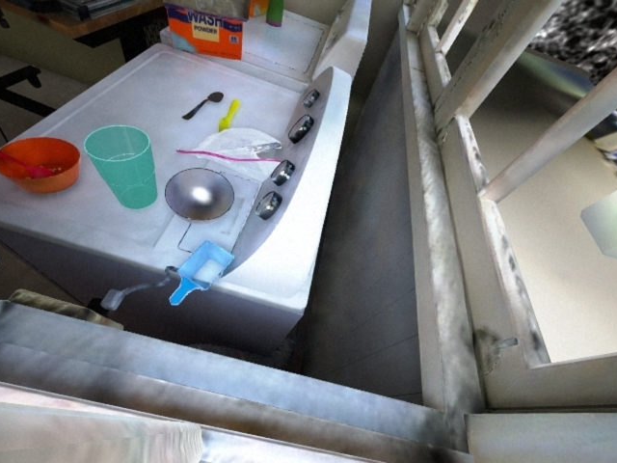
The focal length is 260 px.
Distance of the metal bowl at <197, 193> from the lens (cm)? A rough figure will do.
55 centimetres
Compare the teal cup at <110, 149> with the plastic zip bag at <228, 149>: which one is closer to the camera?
The teal cup
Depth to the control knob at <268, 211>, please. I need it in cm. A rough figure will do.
44 centimetres
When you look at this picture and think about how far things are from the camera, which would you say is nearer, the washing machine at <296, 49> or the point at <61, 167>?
The point at <61, 167>
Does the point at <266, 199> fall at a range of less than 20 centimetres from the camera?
No
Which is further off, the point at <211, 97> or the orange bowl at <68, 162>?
The point at <211, 97>
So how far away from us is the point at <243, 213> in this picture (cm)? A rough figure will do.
57 centimetres
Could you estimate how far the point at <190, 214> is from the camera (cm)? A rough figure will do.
53 centimetres
